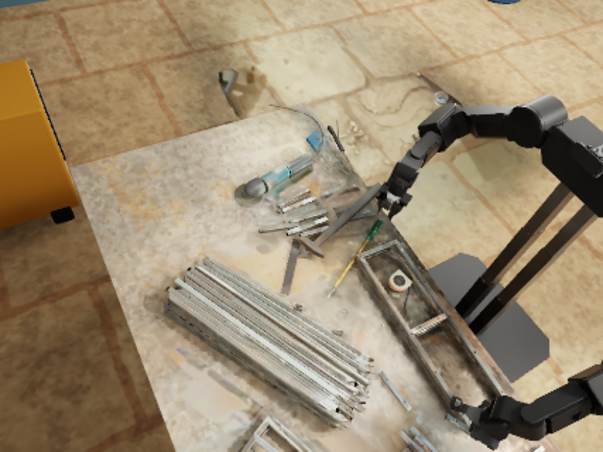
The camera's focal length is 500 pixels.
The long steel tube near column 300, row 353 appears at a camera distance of 1.4 m.
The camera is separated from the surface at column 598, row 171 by 1.2 m.
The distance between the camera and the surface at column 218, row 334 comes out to 1.4 m.
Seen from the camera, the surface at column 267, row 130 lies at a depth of 2.0 m.
